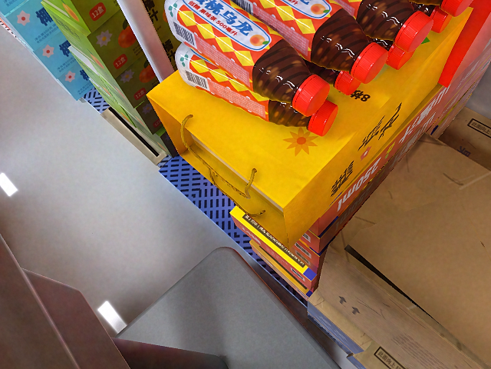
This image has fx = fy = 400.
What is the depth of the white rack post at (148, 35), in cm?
102.0
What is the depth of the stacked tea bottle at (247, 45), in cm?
41.3
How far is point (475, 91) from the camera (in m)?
1.102
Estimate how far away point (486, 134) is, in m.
1.092
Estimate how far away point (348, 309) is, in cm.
84.9
